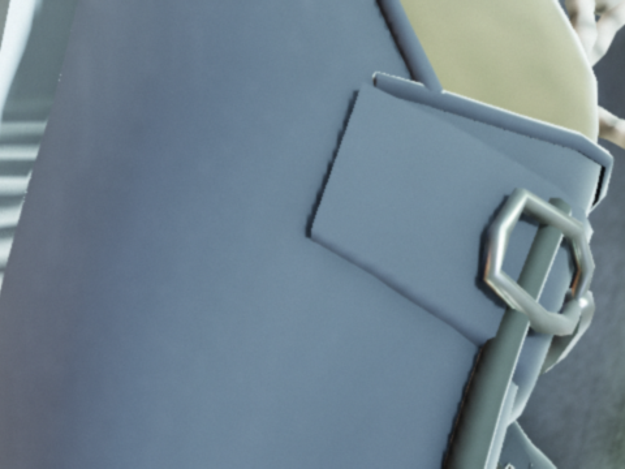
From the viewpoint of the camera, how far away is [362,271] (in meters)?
0.071

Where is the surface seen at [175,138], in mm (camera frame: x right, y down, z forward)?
(-15, -10, 73)

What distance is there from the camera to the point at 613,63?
36.9cm

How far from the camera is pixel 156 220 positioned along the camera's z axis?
0.217ft

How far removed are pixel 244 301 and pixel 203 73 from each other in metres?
0.031

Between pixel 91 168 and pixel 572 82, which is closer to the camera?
pixel 91 168

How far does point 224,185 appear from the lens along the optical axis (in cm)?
6.9

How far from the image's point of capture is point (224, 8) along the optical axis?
0.290ft

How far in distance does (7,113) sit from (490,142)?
6.2 cm

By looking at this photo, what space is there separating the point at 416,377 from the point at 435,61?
0.156 feet

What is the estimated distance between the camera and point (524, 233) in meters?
0.085

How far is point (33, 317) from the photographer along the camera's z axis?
0.064 m

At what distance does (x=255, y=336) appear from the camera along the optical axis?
62 millimetres

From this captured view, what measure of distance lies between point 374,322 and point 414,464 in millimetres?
14

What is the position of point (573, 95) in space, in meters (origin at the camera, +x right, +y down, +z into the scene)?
(0.041, -0.022, 0.108)

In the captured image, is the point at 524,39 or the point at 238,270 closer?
the point at 238,270

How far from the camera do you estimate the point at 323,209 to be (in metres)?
0.070

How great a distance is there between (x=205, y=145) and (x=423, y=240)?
0.026 m

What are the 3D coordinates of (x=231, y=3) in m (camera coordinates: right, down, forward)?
(-0.011, -0.031, 0.089)

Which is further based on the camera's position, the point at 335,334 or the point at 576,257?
the point at 576,257
